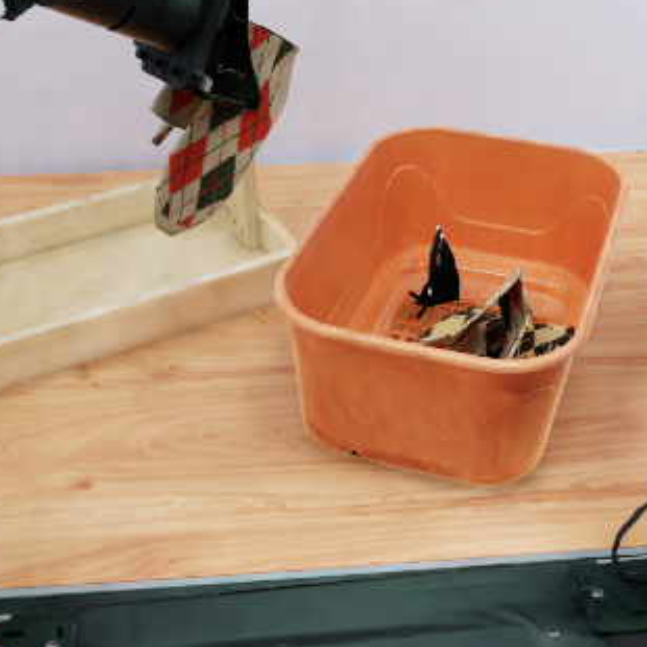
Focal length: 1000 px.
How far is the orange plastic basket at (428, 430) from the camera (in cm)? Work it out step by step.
Actual span ≈ 28.1 cm
Edge pixels: (292, 252), (588, 337)
Span in the image = √((588 − 292)² + (337 − 252)²) = 308 px
Depth = focal length × actual span / span in the image = 1000 × 28.1 / 308 = 91.2 cm
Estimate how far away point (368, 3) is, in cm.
126.9
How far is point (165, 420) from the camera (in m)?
1.00
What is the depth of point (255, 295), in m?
1.12
